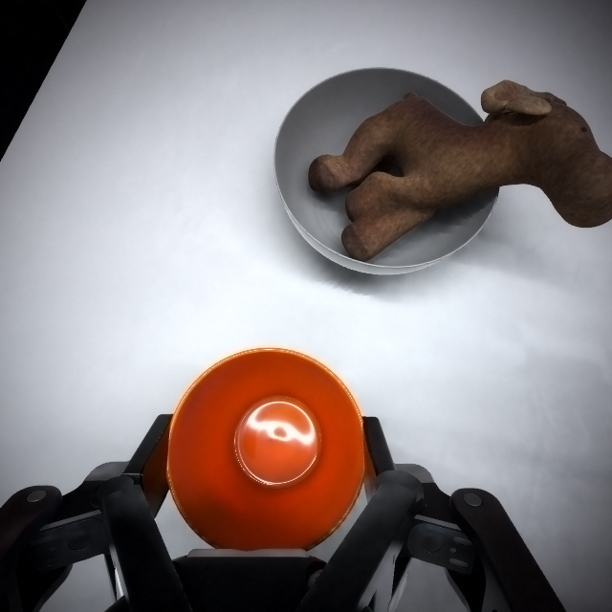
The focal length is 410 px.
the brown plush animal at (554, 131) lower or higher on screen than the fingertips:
higher
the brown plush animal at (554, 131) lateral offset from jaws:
right: 16.3 centimeters
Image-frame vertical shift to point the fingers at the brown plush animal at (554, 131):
up
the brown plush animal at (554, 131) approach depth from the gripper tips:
11.0 centimeters
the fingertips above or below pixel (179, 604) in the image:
above
